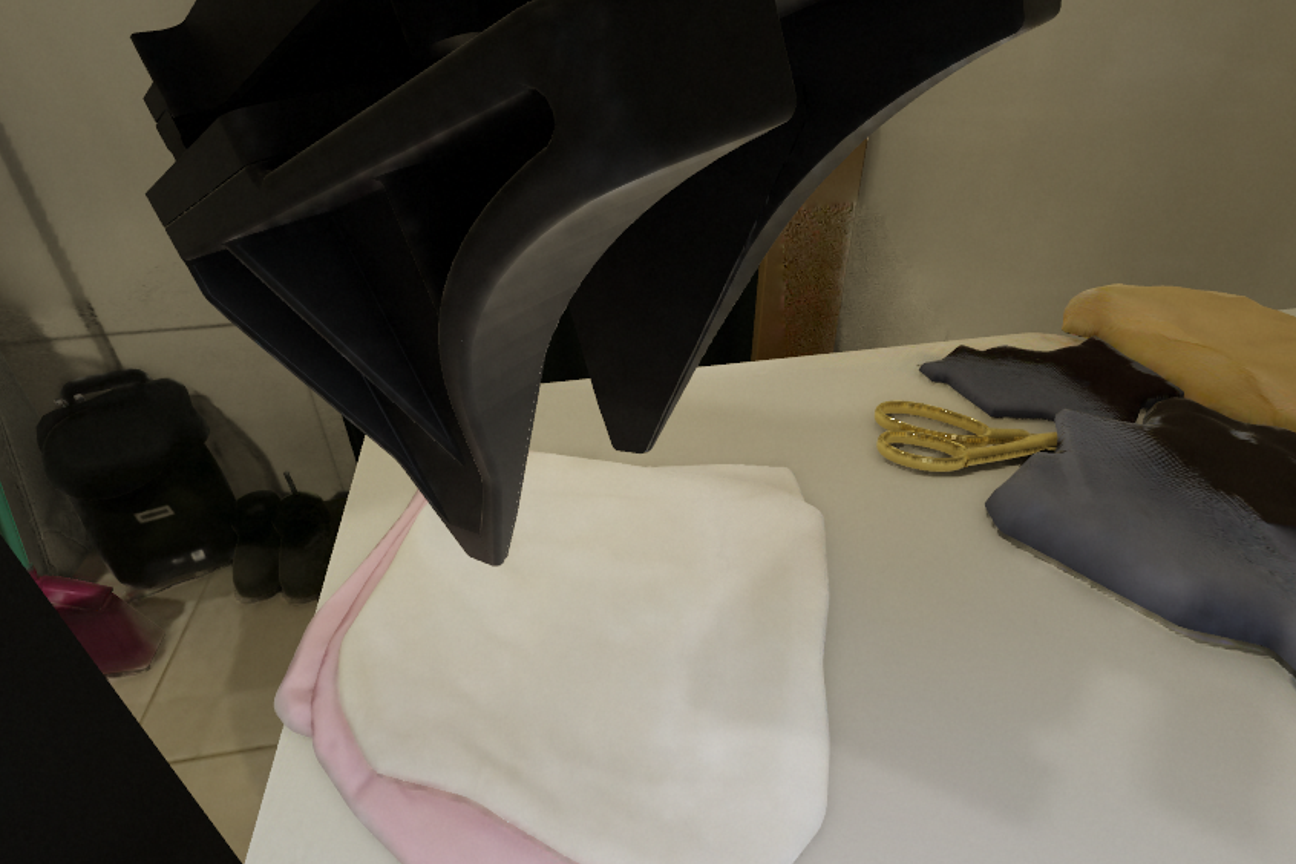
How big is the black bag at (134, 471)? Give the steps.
True size ≈ 40.6 cm
Endpoints: (98, 373), (174, 577)
Apparent size = √((174 - 98)² + (577 - 373)²) = 218 px
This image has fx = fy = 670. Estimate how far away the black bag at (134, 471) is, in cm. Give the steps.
Depth = focal length × true size / apparent size = 670 × 40.6 / 218 = 124.8 cm
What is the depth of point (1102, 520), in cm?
29.1
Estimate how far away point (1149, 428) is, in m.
0.343
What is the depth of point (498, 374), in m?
0.083
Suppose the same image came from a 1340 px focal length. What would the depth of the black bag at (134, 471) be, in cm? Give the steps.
Depth = focal length × true size / apparent size = 1340 × 40.6 / 218 = 249.6 cm
